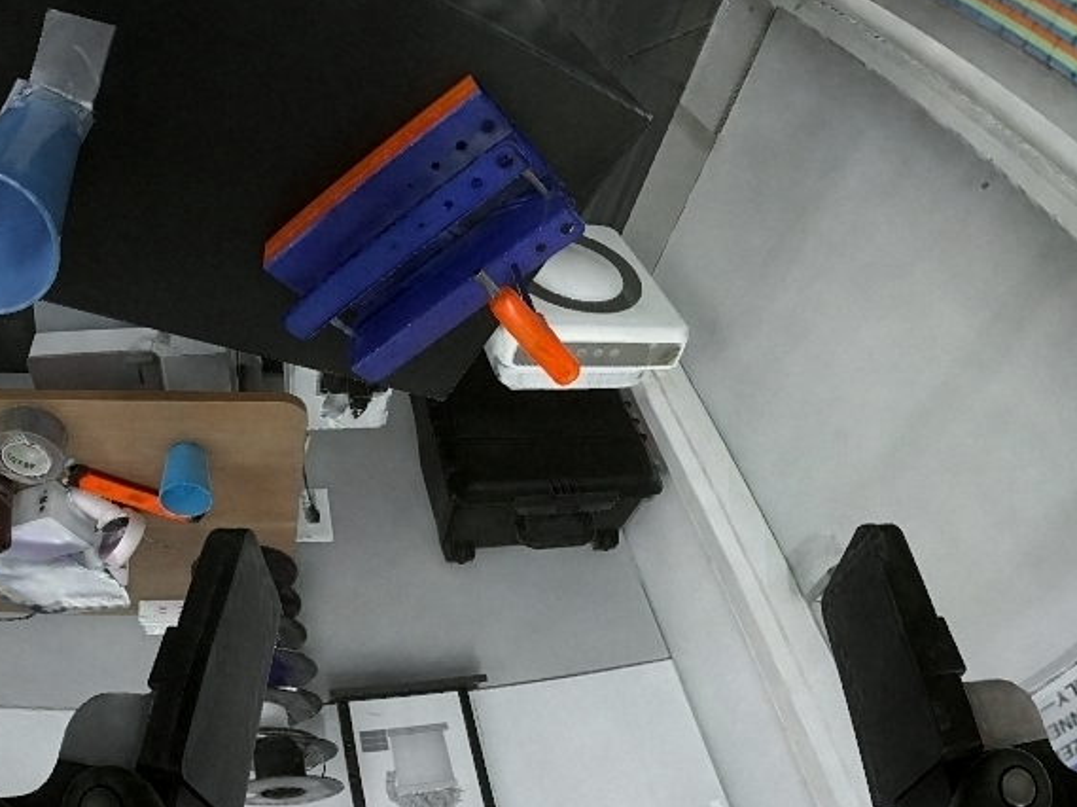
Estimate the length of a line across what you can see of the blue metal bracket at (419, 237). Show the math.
Real size ≈ 19.5 cm
Edge pixels: (297, 336), (533, 147)
Size in the image = √((533 - 297)² + (336 - 147)²) = 302 px
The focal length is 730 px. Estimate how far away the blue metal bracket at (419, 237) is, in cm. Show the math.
Depth = focal length × real size / size in the image = 730 × 19.5 / 302 = 47.1 cm
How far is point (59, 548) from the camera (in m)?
0.96
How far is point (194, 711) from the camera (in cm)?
7.3
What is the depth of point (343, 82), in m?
0.43
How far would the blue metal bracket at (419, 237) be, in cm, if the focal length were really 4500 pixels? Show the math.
Depth = focal length × real size / size in the image = 4500 × 19.5 / 302 = 290.6 cm
